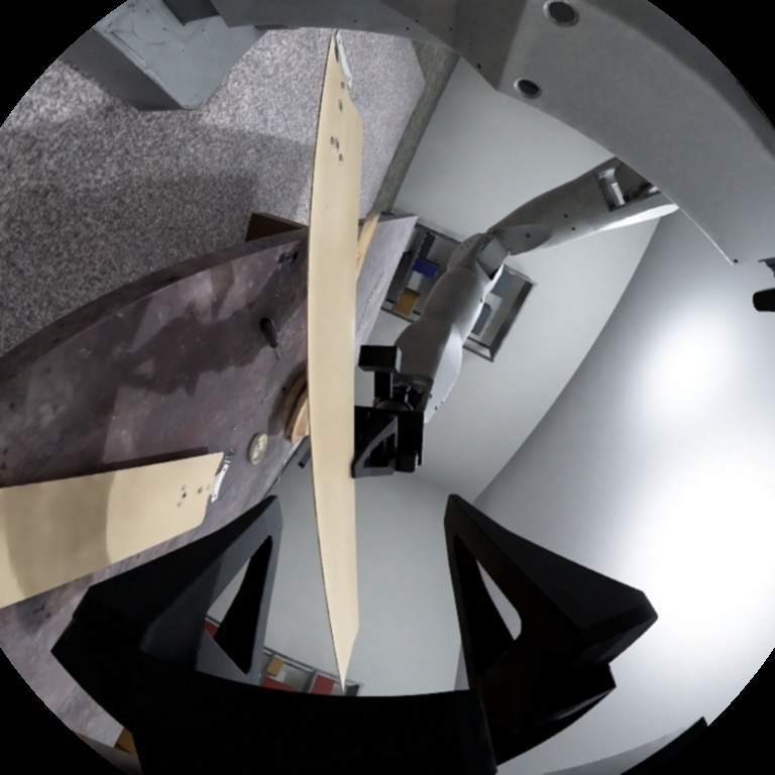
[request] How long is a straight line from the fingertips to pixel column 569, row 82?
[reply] Approximately 41.4cm
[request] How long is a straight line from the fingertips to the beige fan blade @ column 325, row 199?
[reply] Approximately 18.2cm
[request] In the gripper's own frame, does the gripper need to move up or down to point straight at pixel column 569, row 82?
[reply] Up
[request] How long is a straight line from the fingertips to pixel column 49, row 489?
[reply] Approximately 24.7cm
